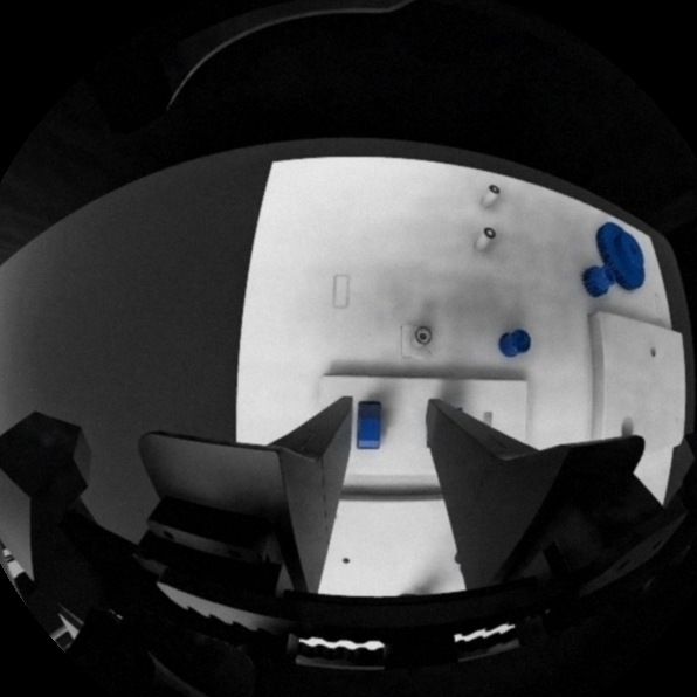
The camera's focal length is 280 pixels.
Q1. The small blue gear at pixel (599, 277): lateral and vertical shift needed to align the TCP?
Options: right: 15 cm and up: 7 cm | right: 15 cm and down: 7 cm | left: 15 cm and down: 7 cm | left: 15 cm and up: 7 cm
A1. right: 15 cm and up: 7 cm

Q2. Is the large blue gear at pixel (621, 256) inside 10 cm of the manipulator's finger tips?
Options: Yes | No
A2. No

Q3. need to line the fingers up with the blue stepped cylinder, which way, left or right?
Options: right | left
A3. right

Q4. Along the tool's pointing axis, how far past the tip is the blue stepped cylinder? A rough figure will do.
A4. 4 cm

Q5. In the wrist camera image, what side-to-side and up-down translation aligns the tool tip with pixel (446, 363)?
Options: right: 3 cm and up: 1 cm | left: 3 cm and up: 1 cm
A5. right: 3 cm and up: 1 cm

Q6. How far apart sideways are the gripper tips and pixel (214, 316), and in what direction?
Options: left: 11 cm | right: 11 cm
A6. left: 11 cm

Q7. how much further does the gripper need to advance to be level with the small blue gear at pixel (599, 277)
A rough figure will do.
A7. 6 cm

